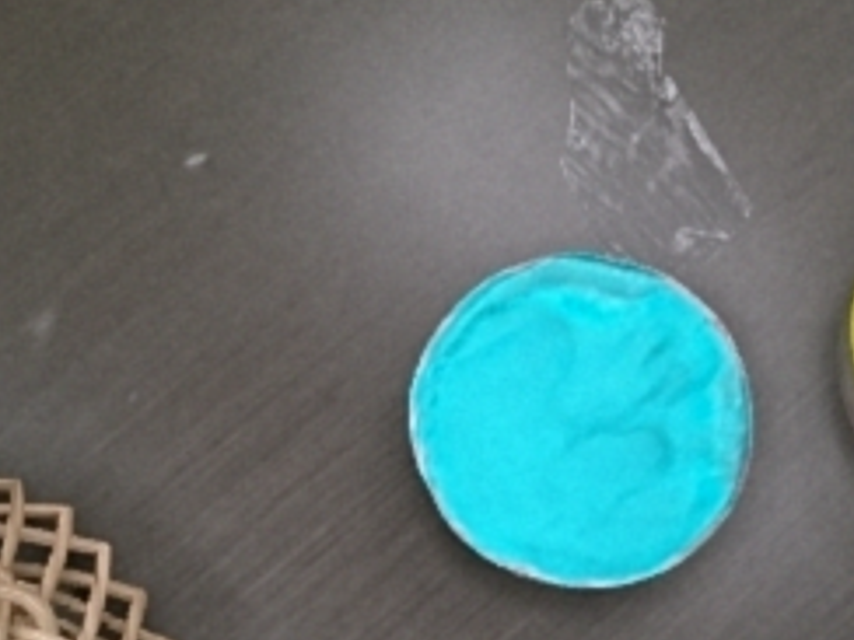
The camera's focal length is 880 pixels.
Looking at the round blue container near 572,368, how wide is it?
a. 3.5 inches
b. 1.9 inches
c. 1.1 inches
a

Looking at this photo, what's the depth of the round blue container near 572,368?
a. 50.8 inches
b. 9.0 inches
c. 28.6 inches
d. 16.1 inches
b

